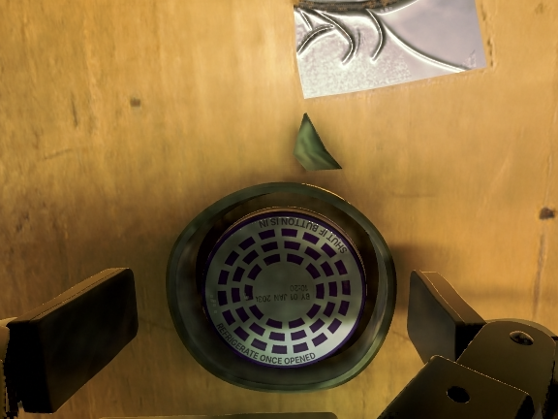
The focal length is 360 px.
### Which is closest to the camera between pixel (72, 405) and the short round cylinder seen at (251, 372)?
The short round cylinder seen at (251, 372).

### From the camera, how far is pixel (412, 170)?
Roughly 0.137 m.

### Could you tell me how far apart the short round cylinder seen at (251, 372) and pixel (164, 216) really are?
Roughly 0.071 m.

